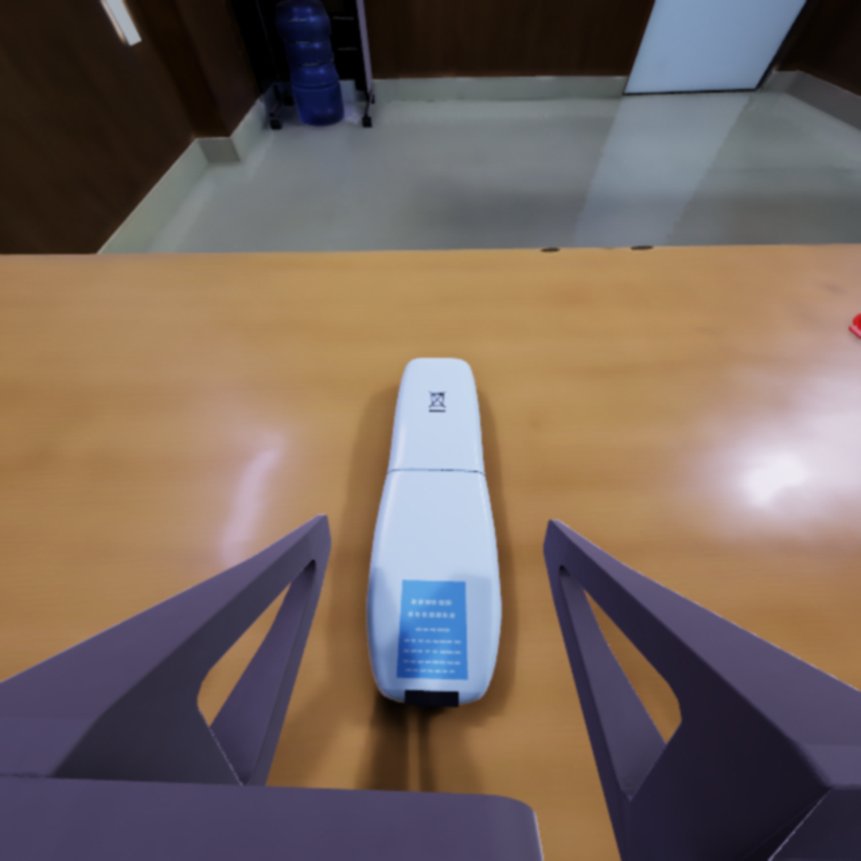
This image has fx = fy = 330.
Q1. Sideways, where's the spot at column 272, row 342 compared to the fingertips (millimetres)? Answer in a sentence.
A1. Measured sideways from the fingers, the position of the spot at column 272, row 342 is 111 mm left.

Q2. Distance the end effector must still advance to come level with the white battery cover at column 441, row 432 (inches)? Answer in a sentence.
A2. The forward distance from the fingertips along the gripper's pointing direction to the white battery cover at column 441, row 432 is 2.0 in.

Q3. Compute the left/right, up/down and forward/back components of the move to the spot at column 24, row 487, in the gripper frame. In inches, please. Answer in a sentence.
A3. The gripper should go 8.2 in left, 0.7 in down and 1.7 in forward.

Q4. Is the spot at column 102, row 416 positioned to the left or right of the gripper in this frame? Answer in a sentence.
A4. To line up with the spot at column 102, row 416, the gripper must shift left.

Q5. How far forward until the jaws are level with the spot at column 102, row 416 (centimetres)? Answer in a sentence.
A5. Depth-wise, along the approach, the spot at column 102, row 416 lies in front of the fingers by 8.1 cm.

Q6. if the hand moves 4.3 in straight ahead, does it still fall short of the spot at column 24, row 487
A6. No

